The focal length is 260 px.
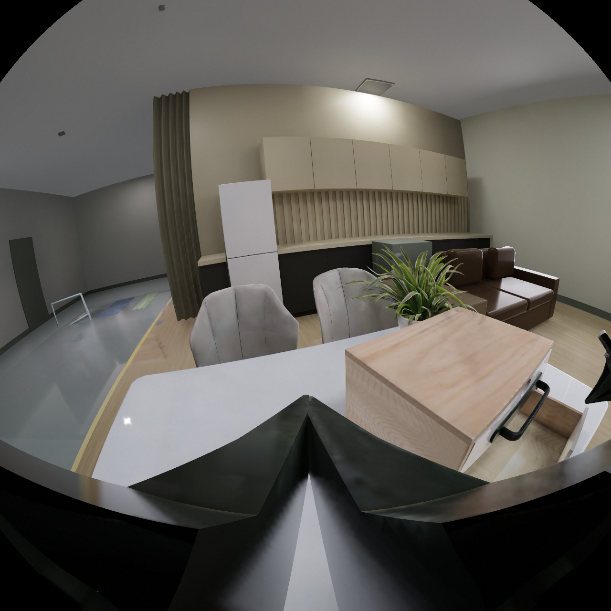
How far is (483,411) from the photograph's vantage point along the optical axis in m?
0.25

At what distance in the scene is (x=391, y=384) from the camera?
0.34m

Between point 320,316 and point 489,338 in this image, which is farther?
point 320,316

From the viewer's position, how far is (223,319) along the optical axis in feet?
3.40

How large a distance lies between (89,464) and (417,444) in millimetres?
1888

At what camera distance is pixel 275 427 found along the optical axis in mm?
47

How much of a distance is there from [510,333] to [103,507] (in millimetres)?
580

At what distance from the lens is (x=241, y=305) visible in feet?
3.43

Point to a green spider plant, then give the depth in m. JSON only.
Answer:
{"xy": [412, 312], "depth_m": 0.737}

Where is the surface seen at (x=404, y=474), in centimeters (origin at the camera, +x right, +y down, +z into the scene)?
(1.3, 2.2, 2.8)

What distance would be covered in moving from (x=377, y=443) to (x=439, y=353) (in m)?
0.41

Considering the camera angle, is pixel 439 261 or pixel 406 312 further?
pixel 406 312

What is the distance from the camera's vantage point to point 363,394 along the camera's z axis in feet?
1.35

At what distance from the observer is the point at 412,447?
1.015 feet

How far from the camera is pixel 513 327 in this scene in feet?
1.39

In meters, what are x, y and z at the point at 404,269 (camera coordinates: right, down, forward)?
(0.283, -0.102, 0.704)

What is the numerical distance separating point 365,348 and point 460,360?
0.537ft

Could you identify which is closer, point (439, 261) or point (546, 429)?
point (546, 429)
